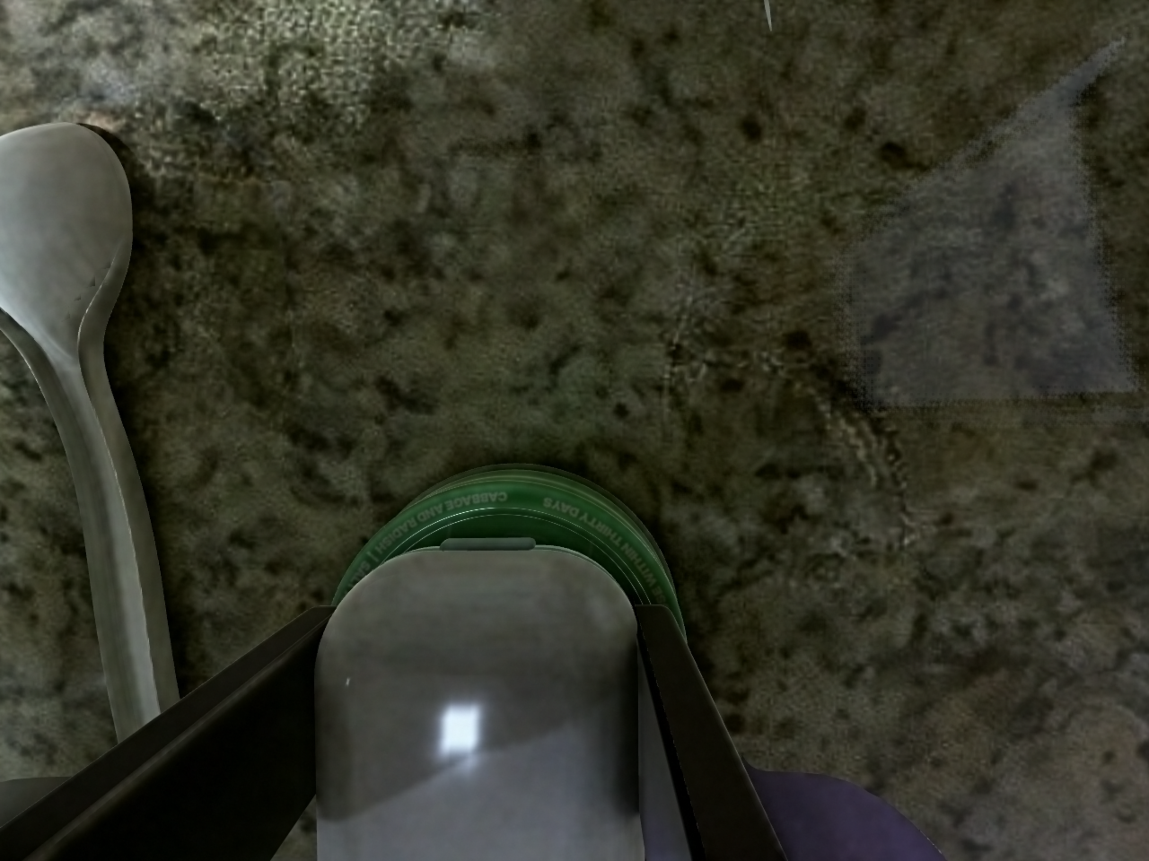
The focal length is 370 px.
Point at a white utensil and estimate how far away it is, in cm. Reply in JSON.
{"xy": [90, 210], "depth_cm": 7.7}
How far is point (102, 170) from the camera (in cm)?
8.0
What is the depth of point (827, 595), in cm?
8.5
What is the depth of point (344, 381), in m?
0.086
